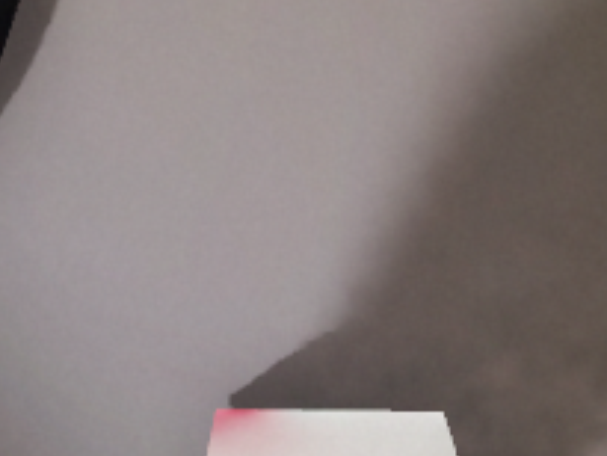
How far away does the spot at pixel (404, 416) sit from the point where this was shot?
0.087 metres
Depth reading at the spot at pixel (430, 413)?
0.088 metres
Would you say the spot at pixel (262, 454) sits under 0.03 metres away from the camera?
no
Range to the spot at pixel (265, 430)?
0.084 metres
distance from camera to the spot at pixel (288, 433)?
0.084 metres
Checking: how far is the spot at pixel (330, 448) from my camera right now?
0.081 metres
